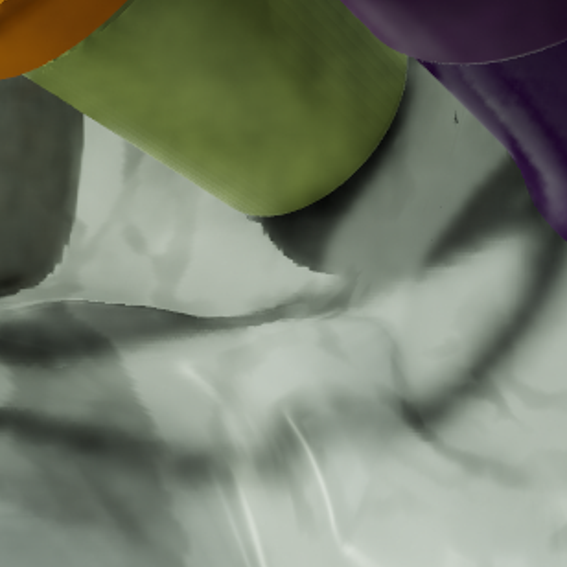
Question: In this picture, how far from the camera is point [428, 85]?
[1] 0.05 m [2] 0.17 m [3] 0.09 m
Answer: [2]

Question: depth from camera for point [407, 83]
[1] 0.33 m [2] 0.18 m
Answer: [2]

Question: Estimate depth: point [431, 78].
[1] 0.05 m [2] 0.03 m [3] 0.10 m [4] 0.17 m
Answer: [4]

Question: Camera-to-point [162, 15] range?
[1] 0.03 m [2] 0.14 m [3] 0.01 m [4] 0.07 m
Answer: [2]

Question: need distance point [431, 78] to point [278, 164]
[1] 0.03 m [2] 0.05 m
Answer: [1]

Question: distance camera point [231, 89]
[1] 0.15 m [2] 0.23 m
Answer: [1]

